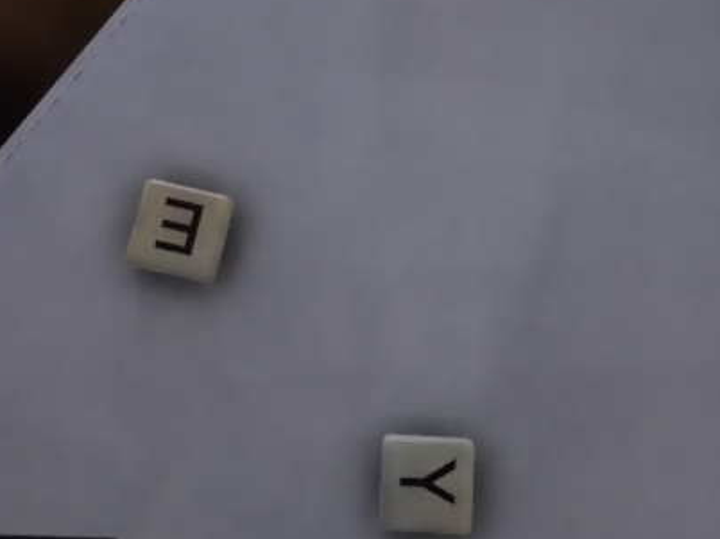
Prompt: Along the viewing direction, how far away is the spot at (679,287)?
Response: 165mm

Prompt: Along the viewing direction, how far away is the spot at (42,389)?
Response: 170mm

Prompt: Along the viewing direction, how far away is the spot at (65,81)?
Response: 185mm

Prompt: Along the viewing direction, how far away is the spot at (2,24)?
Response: 829mm

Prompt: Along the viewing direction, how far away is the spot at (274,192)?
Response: 172mm

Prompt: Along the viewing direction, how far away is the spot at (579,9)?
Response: 173mm

